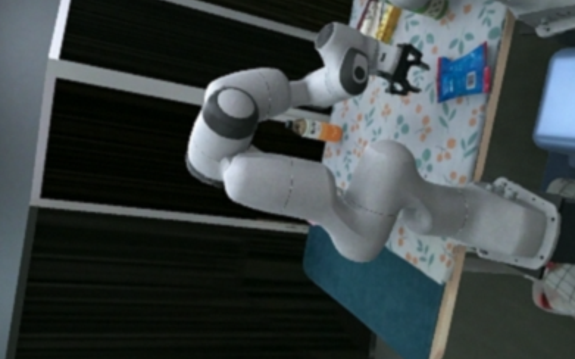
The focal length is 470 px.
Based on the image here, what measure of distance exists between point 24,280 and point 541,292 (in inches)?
69.69

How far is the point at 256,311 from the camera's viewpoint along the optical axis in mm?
2232

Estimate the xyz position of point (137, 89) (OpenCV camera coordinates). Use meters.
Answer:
(-0.553, -0.333, 1.693)

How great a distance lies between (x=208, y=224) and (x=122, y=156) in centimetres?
50.5

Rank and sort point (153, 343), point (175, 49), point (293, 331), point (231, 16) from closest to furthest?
point (175, 49), point (153, 343), point (231, 16), point (293, 331)

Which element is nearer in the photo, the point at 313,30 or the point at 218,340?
the point at 218,340

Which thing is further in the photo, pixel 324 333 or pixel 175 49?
pixel 324 333

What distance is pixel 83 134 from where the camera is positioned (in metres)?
1.728

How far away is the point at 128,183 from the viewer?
1906 mm

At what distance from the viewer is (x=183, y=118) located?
1.817 m

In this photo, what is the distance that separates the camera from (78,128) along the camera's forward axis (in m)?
1.709

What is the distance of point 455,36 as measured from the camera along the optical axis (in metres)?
1.271

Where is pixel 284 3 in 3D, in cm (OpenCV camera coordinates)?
(-1.4, -82.9, 218.8)

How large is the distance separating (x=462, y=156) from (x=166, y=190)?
1.236 meters

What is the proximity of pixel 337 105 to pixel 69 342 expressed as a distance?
142.2 cm

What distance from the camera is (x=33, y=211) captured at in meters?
1.797

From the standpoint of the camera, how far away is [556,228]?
0.954 m
